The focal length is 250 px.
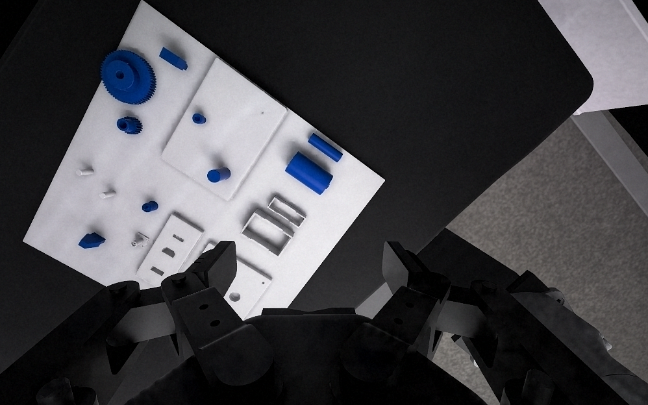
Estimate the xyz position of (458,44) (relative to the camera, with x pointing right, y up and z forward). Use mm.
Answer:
(178, 209, 328)

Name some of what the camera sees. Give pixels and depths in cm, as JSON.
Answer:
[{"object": "large blue disc", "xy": [131, 67], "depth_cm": 30.0}, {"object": "small blue block", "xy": [97, 241], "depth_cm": 35.3}, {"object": "small blue gear", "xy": [128, 123], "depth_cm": 31.3}, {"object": "thin blue rod", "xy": [331, 149], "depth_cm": 33.4}, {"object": "thick blue cylinder", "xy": [315, 180], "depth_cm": 32.4}]

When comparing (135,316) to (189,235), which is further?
(189,235)

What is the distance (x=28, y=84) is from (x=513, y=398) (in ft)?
1.798

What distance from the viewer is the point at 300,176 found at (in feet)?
1.064

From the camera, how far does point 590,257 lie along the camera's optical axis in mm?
1268

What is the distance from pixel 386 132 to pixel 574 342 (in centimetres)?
36.6

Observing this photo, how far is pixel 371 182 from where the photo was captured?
0.360 m

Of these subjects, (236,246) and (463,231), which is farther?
(463,231)

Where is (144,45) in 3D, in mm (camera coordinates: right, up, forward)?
(-227, 199, 312)

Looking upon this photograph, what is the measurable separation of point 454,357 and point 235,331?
1.730 metres

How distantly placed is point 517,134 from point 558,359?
15.36 inches

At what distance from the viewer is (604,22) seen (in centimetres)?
76.3

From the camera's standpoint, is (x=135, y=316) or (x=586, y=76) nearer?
(x=135, y=316)

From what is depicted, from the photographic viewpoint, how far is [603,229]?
4.052 ft

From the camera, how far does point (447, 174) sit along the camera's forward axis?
36.7cm

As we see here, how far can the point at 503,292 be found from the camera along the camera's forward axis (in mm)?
92

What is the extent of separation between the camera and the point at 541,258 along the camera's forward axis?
4.138 feet
